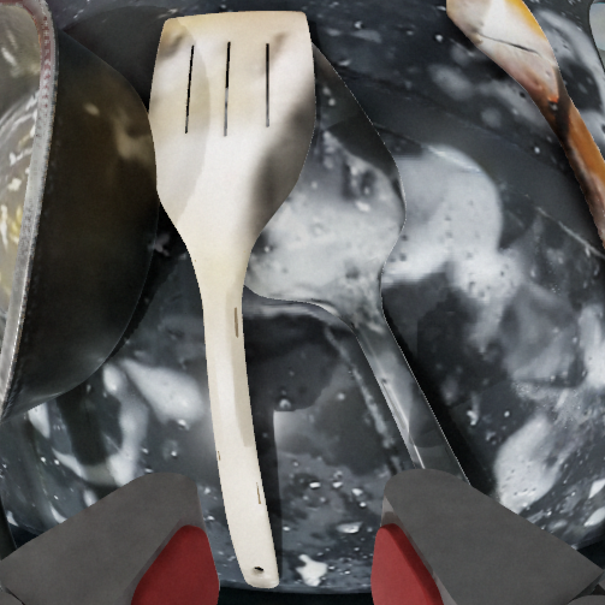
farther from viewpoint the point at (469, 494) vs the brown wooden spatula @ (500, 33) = the brown wooden spatula @ (500, 33)
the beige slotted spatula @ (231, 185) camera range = 12 cm
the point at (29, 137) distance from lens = 14 cm
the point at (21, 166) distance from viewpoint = 14 cm
